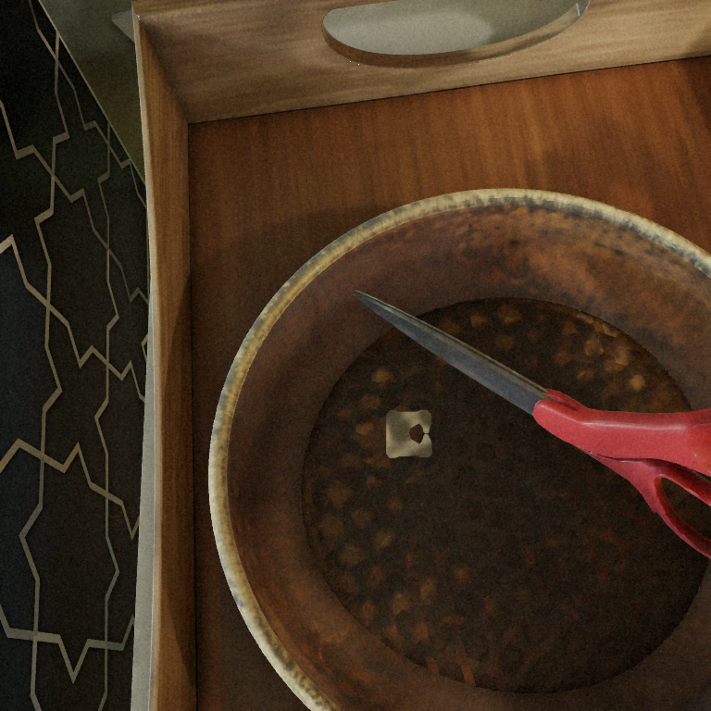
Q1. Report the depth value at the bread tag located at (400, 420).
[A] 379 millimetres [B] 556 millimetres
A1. A

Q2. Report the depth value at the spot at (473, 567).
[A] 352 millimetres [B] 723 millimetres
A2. A

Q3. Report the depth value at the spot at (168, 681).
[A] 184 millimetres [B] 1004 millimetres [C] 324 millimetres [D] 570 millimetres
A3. C

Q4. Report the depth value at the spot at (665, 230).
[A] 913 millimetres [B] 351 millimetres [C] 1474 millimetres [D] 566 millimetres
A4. B

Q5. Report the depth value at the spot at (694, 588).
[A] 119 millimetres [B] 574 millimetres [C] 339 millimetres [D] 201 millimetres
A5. C

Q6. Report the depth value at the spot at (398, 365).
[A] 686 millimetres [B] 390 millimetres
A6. B

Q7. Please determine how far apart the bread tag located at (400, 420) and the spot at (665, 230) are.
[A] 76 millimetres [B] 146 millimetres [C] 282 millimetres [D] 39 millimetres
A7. B

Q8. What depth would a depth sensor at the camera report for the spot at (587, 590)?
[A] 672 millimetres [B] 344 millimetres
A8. B

